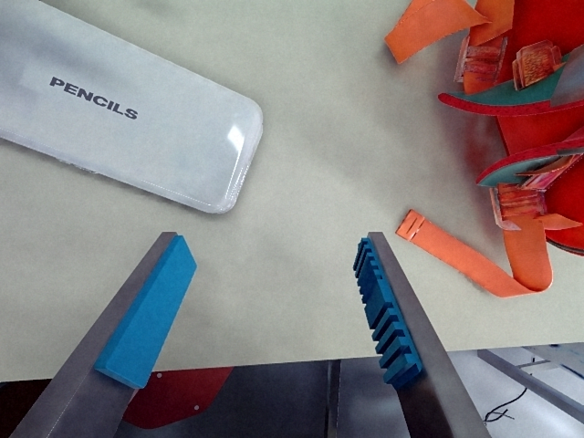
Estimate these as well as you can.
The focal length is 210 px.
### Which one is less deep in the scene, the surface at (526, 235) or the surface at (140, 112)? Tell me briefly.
the surface at (140, 112)

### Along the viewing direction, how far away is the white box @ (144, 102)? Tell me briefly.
The depth is 0.134 m.

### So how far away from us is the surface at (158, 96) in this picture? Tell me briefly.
Roughly 0.136 m.

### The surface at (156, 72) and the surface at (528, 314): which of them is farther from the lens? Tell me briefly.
The more distant is the surface at (528, 314).

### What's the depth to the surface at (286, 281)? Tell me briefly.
I'd estimate 0.176 m.

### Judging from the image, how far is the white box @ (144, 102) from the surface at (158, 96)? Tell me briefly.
Somewhere around 0.010 m.

